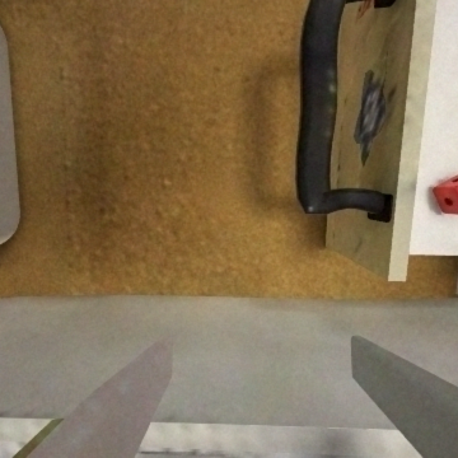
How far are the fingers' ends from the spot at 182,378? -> Around 5.2 inches
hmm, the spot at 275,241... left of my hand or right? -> Right
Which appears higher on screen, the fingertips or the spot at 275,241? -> The spot at 275,241
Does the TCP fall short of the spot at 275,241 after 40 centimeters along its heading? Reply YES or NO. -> NO
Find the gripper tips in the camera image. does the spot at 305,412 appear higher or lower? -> Lower
